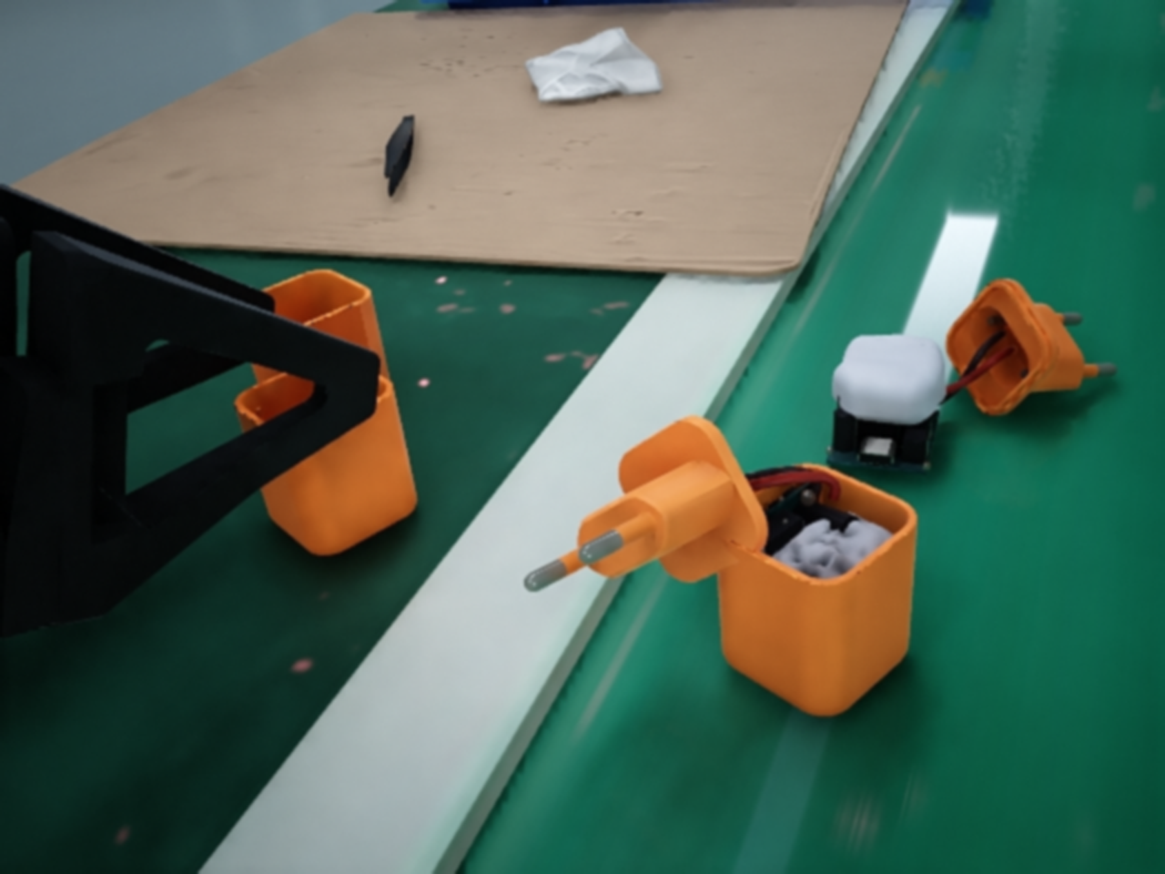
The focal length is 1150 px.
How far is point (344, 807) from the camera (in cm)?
21.4
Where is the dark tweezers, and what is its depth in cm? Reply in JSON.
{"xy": [394, 148], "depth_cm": 50.1}
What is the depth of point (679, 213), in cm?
43.0
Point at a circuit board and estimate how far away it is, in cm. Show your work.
Position in the image: (892, 396)
Edge pixels: (913, 472), (927, 338)
Apparent size = √((927 - 913)² + (472 - 338)²) = 135 px
Real size ≈ 3.5 cm
Distance from the camera = focal length · real size / apparent size = 1150 · 3.5 / 135 = 29.8 cm
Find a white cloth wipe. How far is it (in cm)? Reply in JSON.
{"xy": [617, 64], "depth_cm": 57.0}
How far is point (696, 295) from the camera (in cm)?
37.9
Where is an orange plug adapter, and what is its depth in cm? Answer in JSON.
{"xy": [783, 623], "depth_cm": 22.0}
